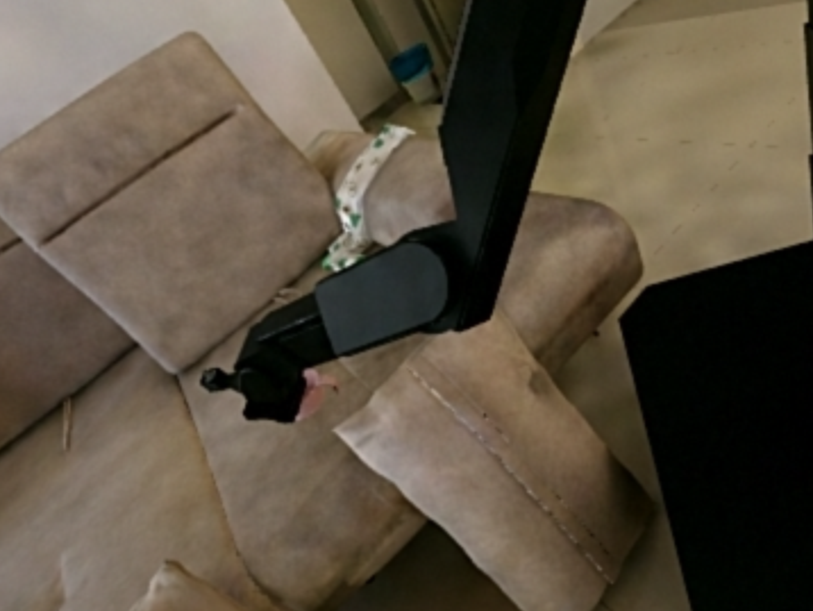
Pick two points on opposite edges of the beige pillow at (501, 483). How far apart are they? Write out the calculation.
Real size ≈ 25.5 cm
Endpoints: (452, 535), (574, 408)
Size in pixels = √((574 − 452)² + (535 − 408)²) = 176 px
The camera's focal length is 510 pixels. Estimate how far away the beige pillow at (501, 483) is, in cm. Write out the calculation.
Distance from the camera = focal length × real size / size in pixels = 510 × 25.5 / 176 = 73.9 cm
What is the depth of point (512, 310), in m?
0.849
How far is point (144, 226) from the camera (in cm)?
113.0
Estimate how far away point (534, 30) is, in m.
0.406
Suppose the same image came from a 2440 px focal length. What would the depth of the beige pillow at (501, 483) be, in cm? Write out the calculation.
Distance from the camera = focal length × real size / size in pixels = 2440 × 25.5 / 176 = 353.5 cm
